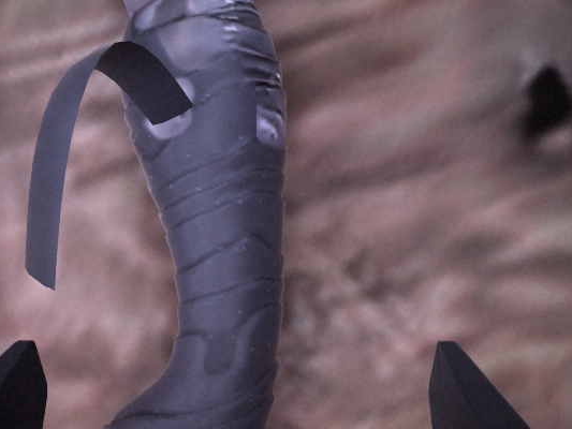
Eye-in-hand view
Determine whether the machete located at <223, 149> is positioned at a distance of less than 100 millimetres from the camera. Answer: nope
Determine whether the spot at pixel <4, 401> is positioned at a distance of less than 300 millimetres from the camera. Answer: yep
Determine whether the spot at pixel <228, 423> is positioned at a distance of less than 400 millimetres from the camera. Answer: yep
